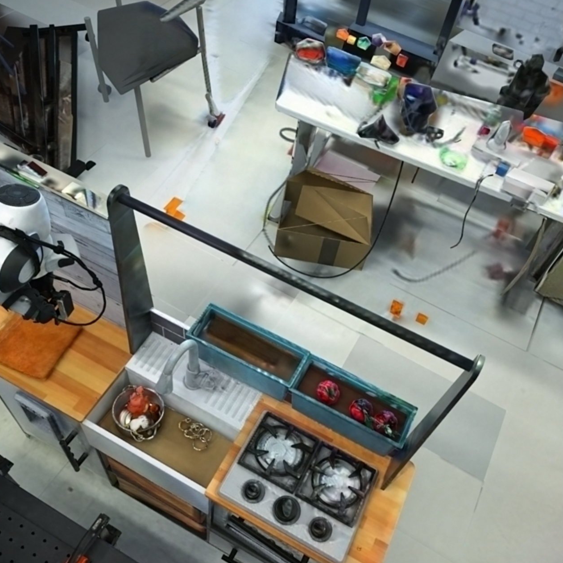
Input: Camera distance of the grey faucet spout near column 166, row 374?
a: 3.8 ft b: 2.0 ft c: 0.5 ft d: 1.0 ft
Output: a
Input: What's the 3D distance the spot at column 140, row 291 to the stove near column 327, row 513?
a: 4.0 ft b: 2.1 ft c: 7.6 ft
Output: b
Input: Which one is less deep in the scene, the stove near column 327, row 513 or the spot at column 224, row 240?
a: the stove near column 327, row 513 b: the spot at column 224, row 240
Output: a
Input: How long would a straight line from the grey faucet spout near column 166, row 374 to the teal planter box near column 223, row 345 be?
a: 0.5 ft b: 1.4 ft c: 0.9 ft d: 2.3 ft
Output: a
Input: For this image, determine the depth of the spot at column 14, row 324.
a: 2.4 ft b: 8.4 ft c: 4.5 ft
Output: c
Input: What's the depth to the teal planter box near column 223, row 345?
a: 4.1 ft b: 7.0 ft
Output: a
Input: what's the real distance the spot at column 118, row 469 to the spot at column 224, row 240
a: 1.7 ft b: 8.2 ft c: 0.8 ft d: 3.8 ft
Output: d
